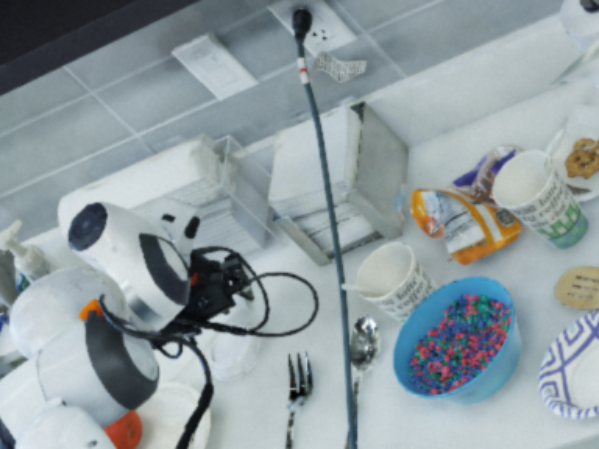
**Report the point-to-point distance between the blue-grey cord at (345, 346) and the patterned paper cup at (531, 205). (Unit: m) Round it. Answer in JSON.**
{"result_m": 0.3}

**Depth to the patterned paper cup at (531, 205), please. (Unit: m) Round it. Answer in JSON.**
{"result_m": 2.7}

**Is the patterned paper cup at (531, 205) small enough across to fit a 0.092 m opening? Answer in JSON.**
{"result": true}

